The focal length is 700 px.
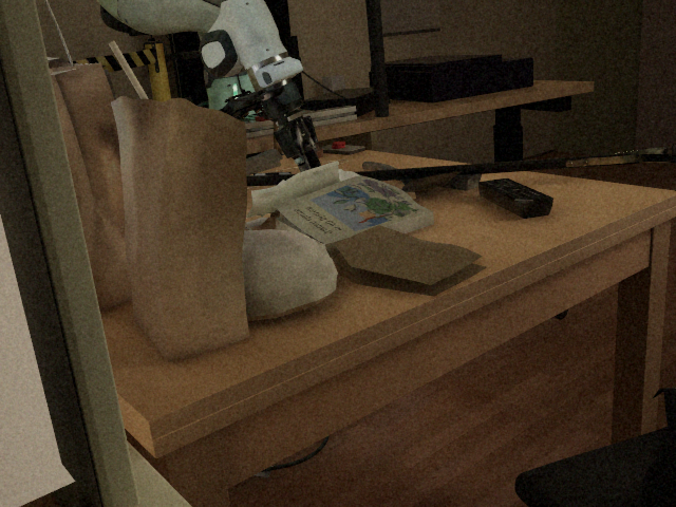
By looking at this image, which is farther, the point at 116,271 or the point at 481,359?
the point at 481,359

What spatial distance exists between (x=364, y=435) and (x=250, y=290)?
1195 millimetres

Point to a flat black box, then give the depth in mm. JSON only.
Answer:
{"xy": [416, 67], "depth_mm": 2119}

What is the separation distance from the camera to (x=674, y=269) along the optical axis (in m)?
2.76

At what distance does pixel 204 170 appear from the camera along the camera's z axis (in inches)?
27.12

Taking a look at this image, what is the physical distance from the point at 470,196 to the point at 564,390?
1026 mm

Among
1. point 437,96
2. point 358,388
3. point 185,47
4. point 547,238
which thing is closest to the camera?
point 358,388

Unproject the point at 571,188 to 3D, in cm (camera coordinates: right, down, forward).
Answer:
(39.3, -10.9, 117.1)

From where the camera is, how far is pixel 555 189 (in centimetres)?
117.4

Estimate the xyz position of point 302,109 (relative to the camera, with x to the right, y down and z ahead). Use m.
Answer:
(-0.100, -0.408, 1.975)

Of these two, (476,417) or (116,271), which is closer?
(116,271)

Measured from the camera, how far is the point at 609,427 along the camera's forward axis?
5.874 feet

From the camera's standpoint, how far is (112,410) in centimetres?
50.0

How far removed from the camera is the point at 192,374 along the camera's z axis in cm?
65.1

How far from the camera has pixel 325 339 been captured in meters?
0.70

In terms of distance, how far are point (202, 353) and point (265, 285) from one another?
4.10 inches

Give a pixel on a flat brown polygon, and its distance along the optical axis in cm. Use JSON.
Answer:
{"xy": [411, 260], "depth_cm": 84.2}

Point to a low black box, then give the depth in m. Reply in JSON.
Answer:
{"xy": [462, 78], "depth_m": 2.104}

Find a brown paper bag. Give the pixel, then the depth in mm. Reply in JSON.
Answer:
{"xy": [187, 251], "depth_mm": 680}

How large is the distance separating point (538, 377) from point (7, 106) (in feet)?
6.14

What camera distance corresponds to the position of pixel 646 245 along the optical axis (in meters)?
1.09
